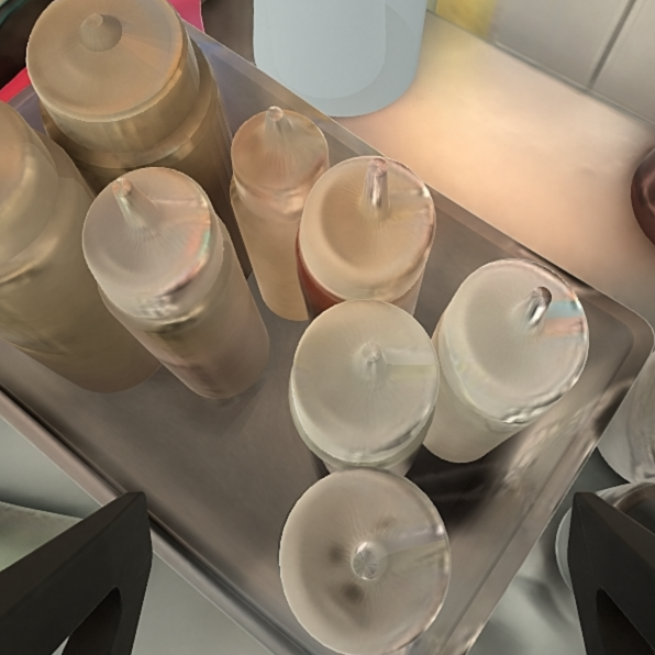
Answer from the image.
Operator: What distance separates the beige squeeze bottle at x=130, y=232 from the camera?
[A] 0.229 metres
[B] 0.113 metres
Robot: A
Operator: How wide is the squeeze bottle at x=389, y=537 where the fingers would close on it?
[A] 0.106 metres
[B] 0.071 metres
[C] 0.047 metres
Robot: C
